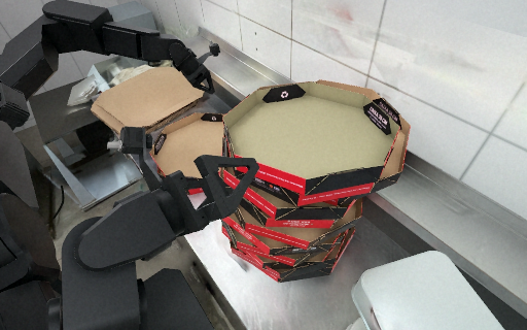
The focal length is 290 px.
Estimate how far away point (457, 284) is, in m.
0.527
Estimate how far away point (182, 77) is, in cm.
150.8
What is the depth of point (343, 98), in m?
0.745
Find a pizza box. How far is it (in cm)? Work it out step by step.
Position in the image: (332, 154)
Endpoints: (229, 151), (396, 123)
Size in pixels = sqrt((396 - 229)^2 + (151 - 123)^2) = 169 px
Physical size: about 36.2 cm
Distance = focal length * physical size / size in pixels = 290 * 36.2 / 169 = 62.1 cm
